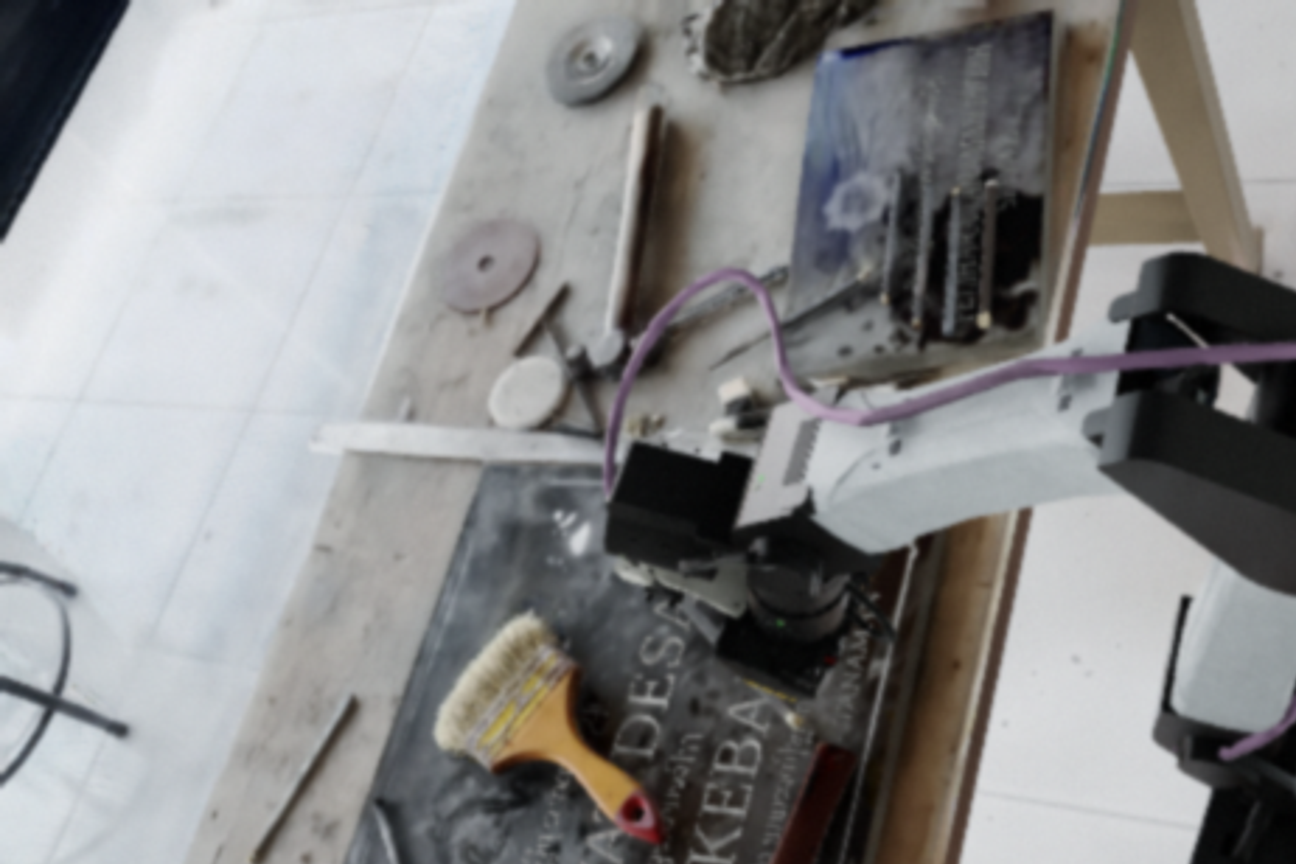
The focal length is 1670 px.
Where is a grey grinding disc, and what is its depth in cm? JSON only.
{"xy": [568, 74], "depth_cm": 154.6}
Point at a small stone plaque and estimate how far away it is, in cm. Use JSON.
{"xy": [957, 91], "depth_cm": 131.5}
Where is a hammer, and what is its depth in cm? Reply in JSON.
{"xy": [624, 295], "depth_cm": 136.0}
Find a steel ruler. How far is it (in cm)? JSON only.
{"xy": [556, 441], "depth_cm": 134.2}
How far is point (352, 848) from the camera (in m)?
1.217
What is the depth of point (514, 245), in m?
1.472
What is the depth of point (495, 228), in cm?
149.4
